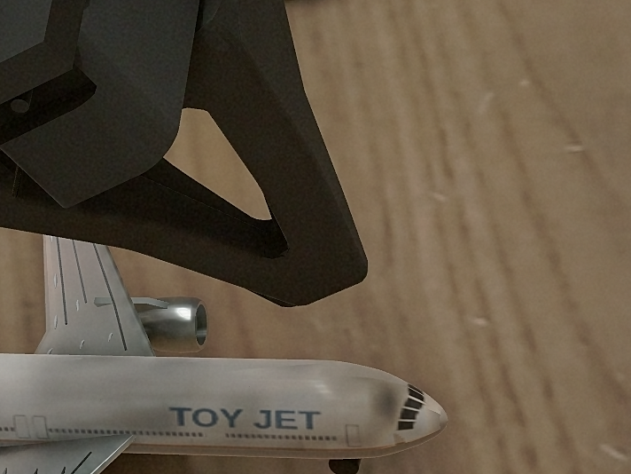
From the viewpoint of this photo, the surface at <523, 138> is 58.2 cm away.
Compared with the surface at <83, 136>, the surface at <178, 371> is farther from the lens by 12.5 cm.
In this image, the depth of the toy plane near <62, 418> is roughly 50.3 cm.
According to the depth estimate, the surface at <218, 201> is 46.0 cm from the camera.
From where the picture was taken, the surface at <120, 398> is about 49.9 cm away.
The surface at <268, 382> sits 49.3 cm from the camera.
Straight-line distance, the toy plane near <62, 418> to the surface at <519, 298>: 9.9 cm.
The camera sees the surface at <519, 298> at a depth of 55.0 cm.
